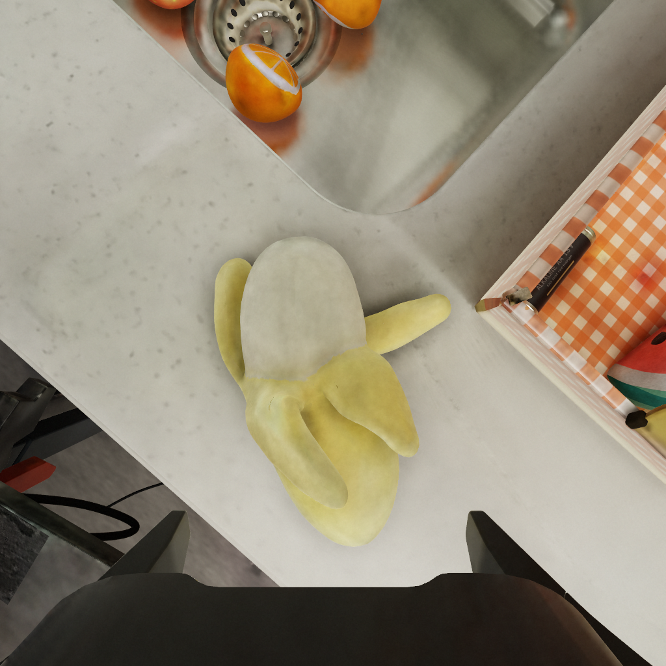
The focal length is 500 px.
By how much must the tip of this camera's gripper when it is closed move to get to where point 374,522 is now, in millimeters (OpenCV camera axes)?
(18, 18, 49)

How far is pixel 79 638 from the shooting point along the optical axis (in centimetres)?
3.2

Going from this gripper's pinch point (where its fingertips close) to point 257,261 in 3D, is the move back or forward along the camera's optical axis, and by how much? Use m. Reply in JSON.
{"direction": "forward", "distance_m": 0.042}

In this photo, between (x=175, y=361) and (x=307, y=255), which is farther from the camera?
(x=175, y=361)

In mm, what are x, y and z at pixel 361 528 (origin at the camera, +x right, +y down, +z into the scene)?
(11, 75, 193)

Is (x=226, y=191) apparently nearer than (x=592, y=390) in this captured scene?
No

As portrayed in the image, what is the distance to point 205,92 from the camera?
235mm

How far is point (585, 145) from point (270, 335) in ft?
0.61

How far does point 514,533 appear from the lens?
242 mm

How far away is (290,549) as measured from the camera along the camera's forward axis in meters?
0.23

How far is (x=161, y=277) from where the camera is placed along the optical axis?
232 millimetres

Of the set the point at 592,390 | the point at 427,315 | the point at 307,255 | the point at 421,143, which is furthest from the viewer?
the point at 421,143

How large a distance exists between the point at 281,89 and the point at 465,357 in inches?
8.88

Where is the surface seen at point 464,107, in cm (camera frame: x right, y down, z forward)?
(10.3, -17.8, 39.4)

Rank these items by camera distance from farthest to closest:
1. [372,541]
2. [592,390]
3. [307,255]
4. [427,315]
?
1. [372,541]
2. [427,315]
3. [307,255]
4. [592,390]

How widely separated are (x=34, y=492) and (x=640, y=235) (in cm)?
120.0

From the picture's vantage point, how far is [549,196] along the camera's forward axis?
0.25m

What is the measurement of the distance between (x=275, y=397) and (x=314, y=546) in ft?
0.32

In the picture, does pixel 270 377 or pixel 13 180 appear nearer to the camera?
pixel 270 377

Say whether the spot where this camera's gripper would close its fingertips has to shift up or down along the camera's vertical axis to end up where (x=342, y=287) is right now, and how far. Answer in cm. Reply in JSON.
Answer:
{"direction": "up", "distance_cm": 7.3}

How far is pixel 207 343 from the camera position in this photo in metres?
0.23

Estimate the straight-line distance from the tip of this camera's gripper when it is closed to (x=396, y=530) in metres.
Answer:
0.10

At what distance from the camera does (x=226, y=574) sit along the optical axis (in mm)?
1087

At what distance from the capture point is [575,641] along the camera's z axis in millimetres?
33

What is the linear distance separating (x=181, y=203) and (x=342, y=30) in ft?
0.81

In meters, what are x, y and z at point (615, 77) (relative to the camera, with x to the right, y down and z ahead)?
(0.141, -0.127, 0.249)

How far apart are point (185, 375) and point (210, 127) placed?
0.12m
